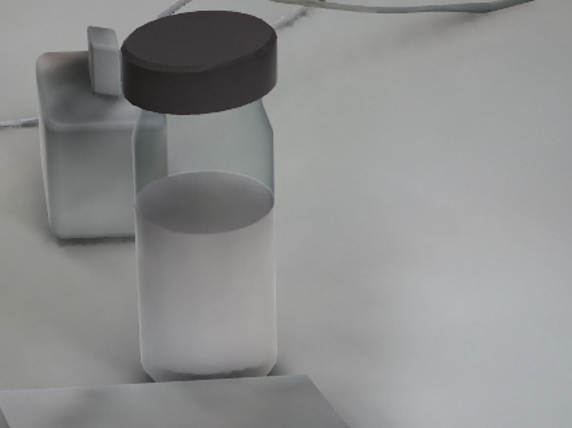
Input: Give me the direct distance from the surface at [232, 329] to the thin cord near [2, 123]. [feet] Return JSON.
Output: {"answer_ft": 1.1}
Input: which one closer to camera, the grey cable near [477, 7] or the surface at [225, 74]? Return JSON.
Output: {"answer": "surface at [225, 74]"}
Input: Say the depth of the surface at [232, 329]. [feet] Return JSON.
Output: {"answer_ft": 4.1}
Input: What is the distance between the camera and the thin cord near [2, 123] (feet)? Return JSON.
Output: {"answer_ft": 5.1}
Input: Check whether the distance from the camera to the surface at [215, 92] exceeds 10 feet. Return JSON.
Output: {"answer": false}
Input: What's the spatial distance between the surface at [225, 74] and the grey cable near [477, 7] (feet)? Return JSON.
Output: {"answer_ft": 1.7}
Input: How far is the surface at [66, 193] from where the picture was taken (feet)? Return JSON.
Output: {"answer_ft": 4.6}
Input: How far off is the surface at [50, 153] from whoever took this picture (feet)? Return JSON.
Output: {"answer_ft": 4.6}
